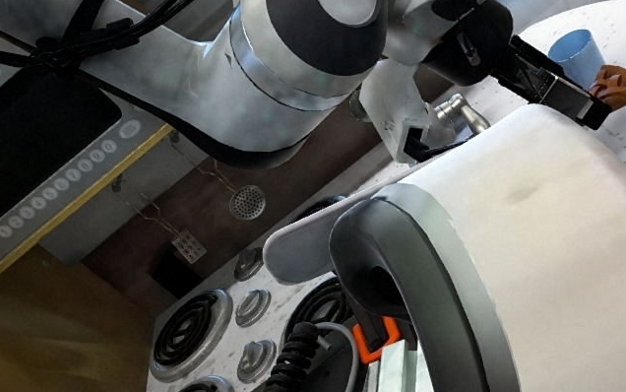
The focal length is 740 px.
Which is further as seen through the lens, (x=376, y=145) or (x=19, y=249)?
(x=376, y=145)

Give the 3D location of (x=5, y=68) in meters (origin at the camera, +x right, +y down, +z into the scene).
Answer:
(-0.289, -0.121, 0.731)

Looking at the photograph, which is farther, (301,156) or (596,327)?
(301,156)

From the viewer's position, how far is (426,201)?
22.8 centimetres

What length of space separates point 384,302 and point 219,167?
715mm

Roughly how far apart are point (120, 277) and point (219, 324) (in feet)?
0.646

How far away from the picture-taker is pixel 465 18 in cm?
54.8

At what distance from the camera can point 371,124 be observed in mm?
974

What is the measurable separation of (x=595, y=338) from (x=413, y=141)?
0.373m

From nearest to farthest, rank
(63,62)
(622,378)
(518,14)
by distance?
(622,378)
(63,62)
(518,14)

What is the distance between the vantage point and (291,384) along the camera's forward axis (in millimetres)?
452

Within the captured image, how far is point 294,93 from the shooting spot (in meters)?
0.474

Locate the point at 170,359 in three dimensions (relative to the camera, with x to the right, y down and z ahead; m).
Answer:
(-0.171, 0.198, 0.928)

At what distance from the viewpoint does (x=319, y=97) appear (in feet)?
1.569

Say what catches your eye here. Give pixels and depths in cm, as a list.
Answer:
- hanging spatula (203, 250): 95.8 cm
- faucet handle (459, 105): 81.3 cm
- hanging slotted spoon (241, 200): 94.0 cm

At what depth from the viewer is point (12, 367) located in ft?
2.624

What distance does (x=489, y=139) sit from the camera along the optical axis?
0.240m
